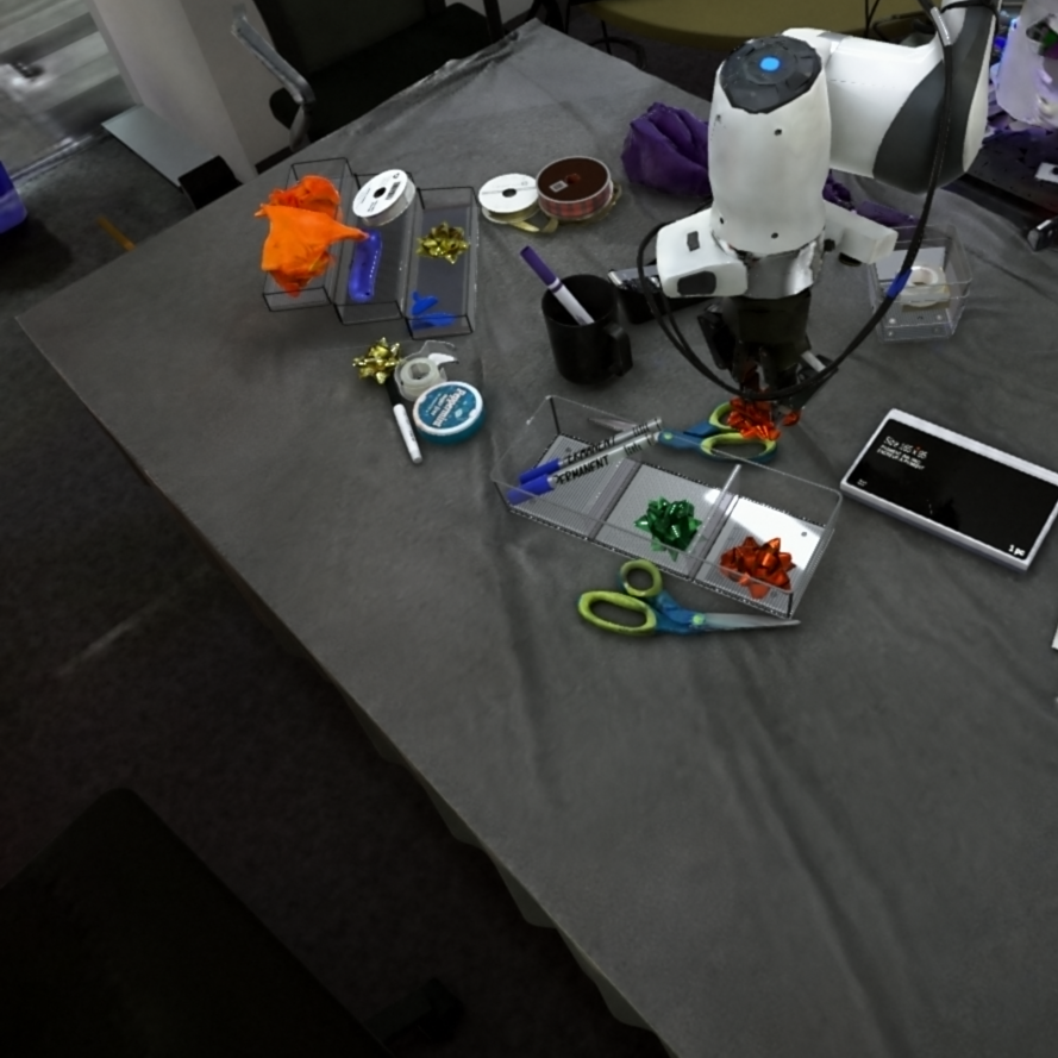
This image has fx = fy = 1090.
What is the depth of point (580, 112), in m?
1.599
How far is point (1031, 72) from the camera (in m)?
1.332
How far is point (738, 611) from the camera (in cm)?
103.9
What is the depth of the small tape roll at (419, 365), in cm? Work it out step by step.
True size ≈ 8.2 cm
Edge pixels: (399, 389), (455, 347)
Size in the image = sqrt((455 - 399)^2 + (389 - 347)^2) = 70 px
Depth = focal length * true size / size in the image = 1090 * 8.2 / 70 = 127.7 cm
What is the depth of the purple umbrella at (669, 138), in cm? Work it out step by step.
True size ≈ 11.6 cm
Edge pixels: (664, 193), (672, 107)
Size in the image = sqrt((672 - 664)^2 + (193 - 107)^2) = 86 px
Depth = focal length * true size / size in the image = 1090 * 11.6 / 86 = 147.0 cm
